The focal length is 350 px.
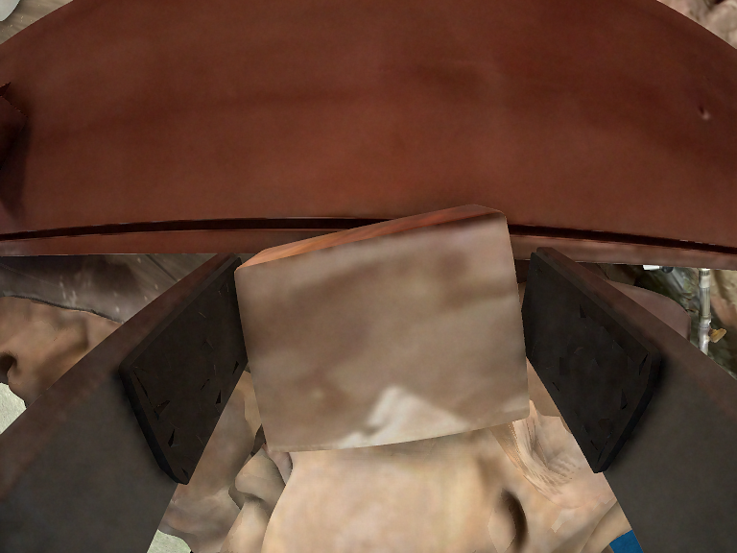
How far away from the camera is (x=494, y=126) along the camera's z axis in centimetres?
9.6

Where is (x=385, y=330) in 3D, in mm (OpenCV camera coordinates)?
(3, 11, 72)

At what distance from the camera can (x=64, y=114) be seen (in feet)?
0.310

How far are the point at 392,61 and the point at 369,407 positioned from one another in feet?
0.316

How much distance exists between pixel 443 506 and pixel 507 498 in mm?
17

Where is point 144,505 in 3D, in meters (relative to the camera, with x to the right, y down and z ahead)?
(-0.031, 0.032, 0.035)

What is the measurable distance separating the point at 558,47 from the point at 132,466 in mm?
151

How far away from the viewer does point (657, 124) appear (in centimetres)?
9.3

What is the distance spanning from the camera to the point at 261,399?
0.077 metres

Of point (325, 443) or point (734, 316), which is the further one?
point (734, 316)

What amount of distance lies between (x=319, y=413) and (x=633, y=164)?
0.129 metres

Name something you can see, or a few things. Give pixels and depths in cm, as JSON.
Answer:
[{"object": "light brown block", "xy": [351, 298], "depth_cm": 7.0}, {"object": "white water pipe", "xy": [705, 326], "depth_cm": 45.9}]

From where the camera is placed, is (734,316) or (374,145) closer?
(374,145)

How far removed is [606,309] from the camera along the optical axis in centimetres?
4.6

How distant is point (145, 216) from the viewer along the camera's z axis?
0.334ft

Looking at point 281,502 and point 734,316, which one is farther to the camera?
point 734,316

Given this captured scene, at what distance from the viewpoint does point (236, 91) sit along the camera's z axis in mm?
95

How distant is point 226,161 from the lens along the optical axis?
0.099 m
